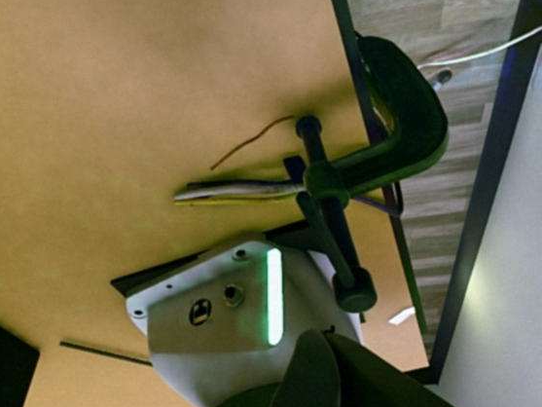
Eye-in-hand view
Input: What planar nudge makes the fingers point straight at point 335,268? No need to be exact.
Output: Right by 0 inches, up by 1 inch.
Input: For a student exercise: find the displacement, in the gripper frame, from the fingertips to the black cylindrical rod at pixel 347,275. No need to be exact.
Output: Right by 1 inch, up by 1 inch, forward by 1 inch.
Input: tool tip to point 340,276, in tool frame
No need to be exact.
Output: Right by 1 inch, up by 1 inch, forward by 1 inch.
